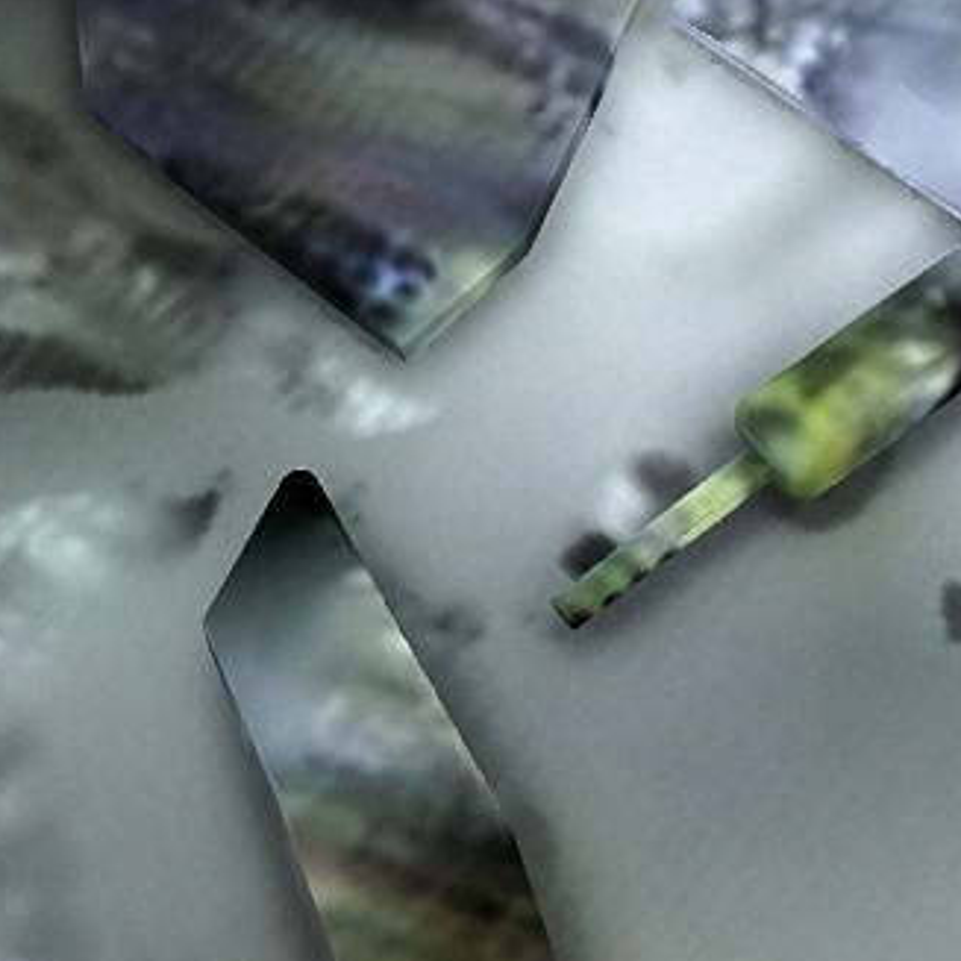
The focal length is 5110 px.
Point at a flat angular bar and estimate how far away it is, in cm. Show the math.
Pixel: (348, 747)
Edges: (315, 941), (523, 867)
Span in pixels = sqrt((523 - 315)^2 + (941 - 867)^2) = 221 px
True span ≈ 3.1 cm
Distance = focal length * true span / span in pixels = 5110 * 3.1 / 221 = 71.7 cm
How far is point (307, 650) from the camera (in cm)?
72.9
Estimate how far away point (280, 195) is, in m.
0.766
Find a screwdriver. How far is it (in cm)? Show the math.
Pixel: (792, 421)
Edges: (848, 323), (918, 423)
Span in pixels = sqrt((918 - 848)^2 + (423 - 323)^2) = 122 px
True span ≈ 1.7 cm
Distance = focal length * true span / span in pixels = 5110 * 1.7 / 122 = 71.2 cm
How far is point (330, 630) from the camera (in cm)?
72.9
